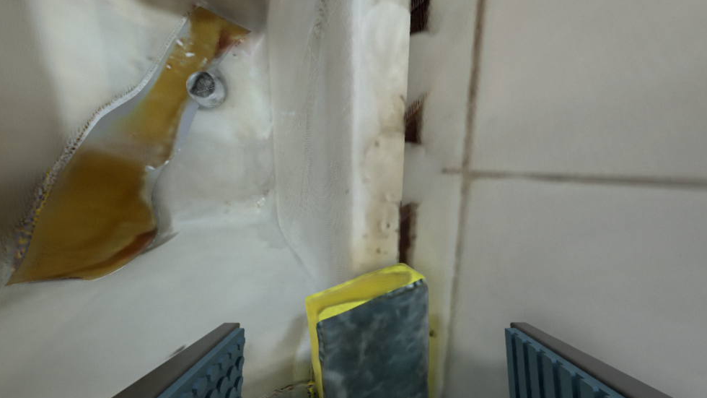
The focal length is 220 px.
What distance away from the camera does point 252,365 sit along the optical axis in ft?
0.39

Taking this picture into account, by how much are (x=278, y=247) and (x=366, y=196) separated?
7.55 inches

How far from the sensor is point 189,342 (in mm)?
137

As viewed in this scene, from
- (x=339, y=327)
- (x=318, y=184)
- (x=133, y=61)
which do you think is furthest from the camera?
(x=133, y=61)

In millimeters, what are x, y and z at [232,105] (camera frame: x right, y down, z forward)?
(-177, -135, 318)

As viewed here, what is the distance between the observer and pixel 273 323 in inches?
5.92

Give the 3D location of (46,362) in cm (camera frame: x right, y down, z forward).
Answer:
(-17.8, 9.5, 12.5)

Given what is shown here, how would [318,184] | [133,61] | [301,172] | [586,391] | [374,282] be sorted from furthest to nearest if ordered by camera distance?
[133,61]
[301,172]
[318,184]
[374,282]
[586,391]

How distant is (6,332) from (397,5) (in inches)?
12.74

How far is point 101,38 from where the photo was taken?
0.744 ft

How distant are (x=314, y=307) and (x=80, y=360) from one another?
0.483 ft

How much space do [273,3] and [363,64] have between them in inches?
9.46

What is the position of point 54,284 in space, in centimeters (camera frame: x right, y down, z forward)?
(-26.2, 7.5, 18.9)

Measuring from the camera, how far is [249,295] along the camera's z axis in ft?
0.60

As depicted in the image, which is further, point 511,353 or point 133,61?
point 133,61

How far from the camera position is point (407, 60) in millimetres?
125

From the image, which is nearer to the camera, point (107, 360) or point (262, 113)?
point (107, 360)

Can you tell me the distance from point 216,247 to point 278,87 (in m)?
0.21

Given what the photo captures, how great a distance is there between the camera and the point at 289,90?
22.2cm

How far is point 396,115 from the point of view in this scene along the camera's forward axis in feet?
0.42

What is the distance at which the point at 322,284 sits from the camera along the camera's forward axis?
177mm

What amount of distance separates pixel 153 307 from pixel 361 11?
0.25m

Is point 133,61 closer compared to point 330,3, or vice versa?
point 330,3
